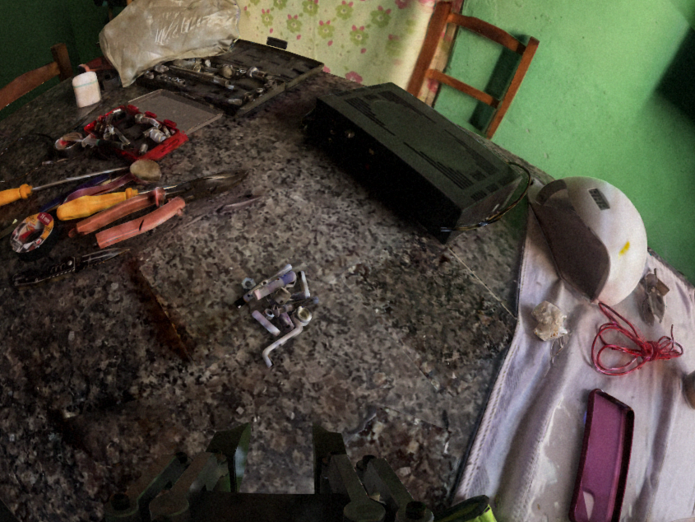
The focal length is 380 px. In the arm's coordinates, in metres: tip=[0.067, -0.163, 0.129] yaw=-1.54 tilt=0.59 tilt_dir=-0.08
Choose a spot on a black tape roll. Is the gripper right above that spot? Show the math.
Black tape roll: at (48, 222)
Spot straight below the gripper: (275, 454)
Error right in the picture ≈ -0.285 m
Error up in the picture ≈ 0.234 m
Picture right, in the arm's axes = (cos(yaw), sin(yaw)) = (cos(-1.54), sin(-1.54)) = (0.031, -1.000)
Picture up, in the arm's axes = (-sin(yaw), cos(yaw)) = (1.000, 0.031)
Move = error right × picture right + error up × picture up = -0.285 × (0.031, -1.000) + 0.234 × (1.000, 0.031) = (0.225, 0.292) m
New position = tip + move = (0.067, -0.163) + (0.225, 0.292) = (0.292, 0.129) m
Distance to move = √(0.225² + 0.292²) = 0.369 m
Lined up (within 0.02 m)? 0.369 ≥ 0.02, so no
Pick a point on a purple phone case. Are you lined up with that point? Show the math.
Purple phone case: at (600, 434)
Spot straight below the gripper: (275, 454)
Error right in the picture ≈ 0.358 m
Error up in the picture ≈ -0.013 m, after correcting for the viewing angle (in raw pixels, the point is above the landing spot)
Picture right, in the arm's axes = (cos(yaw), sin(yaw)) = (cos(-1.54), sin(-1.54)) = (0.031, -1.000)
Picture up, in the arm's axes = (-sin(yaw), cos(yaw)) = (1.000, 0.031)
Move = error right × picture right + error up × picture up = 0.358 × (0.031, -1.000) + (-0.013) × (1.000, 0.031) = (-0.002, -0.358) m
New position = tip + move = (0.067, -0.163) + (-0.002, -0.358) = (0.065, -0.521) m
Distance to move = √((-0.002)² + (-0.358)²) = 0.358 m
Lined up (within 0.02 m)? 0.358 ≥ 0.02, so no
